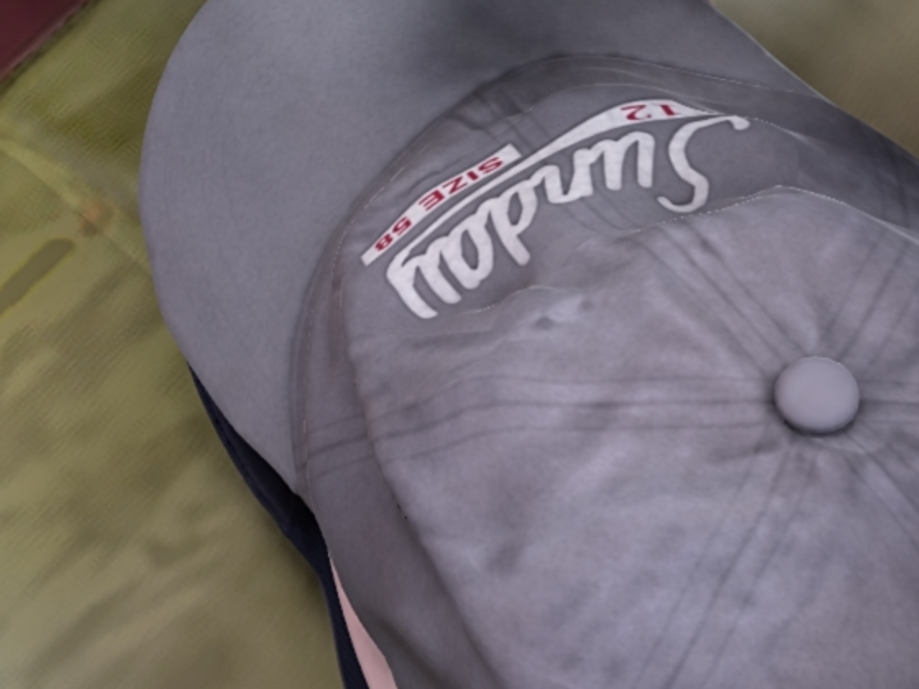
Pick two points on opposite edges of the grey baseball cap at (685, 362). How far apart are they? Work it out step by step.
Physical span ~ 16.1 cm
Edge pixels: (372, 640), (917, 158)
Span in pixels = sqrt((917 - 372)**2 + (640 - 158)**2) = 728 px
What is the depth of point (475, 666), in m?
0.451
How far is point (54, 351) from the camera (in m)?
0.624
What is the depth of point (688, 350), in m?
0.439
